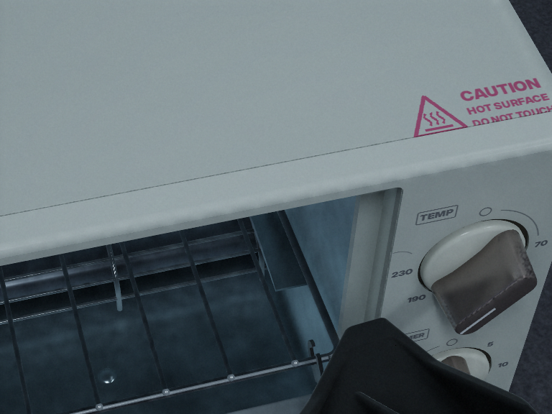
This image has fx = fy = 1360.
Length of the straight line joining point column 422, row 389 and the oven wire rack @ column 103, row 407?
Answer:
I'd say 0.163 meters.
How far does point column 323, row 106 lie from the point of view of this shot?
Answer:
I'd estimate 0.426 meters.
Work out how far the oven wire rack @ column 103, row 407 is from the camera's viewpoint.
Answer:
Roughly 0.467 meters from the viewpoint.
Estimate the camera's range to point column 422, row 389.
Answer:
Its depth is about 0.338 meters.
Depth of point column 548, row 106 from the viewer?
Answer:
It's about 0.431 meters away.
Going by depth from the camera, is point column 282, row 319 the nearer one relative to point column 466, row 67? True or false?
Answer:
false
